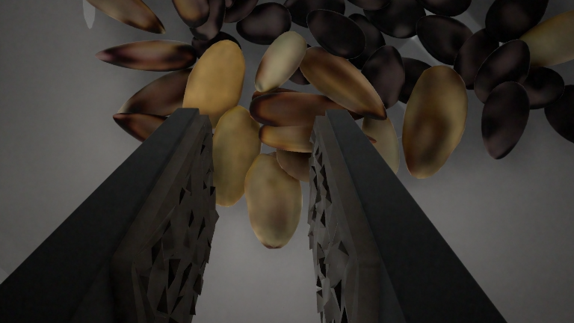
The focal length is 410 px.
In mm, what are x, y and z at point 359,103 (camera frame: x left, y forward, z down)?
(-15, 87, -12)

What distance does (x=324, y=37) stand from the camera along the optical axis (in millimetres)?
93

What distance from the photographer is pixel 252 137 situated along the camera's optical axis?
0.098 meters

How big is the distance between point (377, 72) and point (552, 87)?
0.116 ft

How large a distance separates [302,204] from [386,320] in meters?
0.060

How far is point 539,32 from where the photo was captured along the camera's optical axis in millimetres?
83

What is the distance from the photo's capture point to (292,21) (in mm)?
100

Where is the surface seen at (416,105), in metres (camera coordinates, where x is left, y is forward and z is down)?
(-0.029, 0.091, -0.012)

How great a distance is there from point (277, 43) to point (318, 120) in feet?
0.104

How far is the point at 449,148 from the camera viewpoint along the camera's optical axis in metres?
0.088

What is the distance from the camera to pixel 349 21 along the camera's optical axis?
0.095 m

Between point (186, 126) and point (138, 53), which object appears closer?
point (186, 126)

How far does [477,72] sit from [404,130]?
0.019 m

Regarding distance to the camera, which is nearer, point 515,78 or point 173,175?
point 173,175

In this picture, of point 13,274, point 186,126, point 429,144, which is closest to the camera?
point 13,274

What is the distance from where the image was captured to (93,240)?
0.037 meters

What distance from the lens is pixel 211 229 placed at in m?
0.077
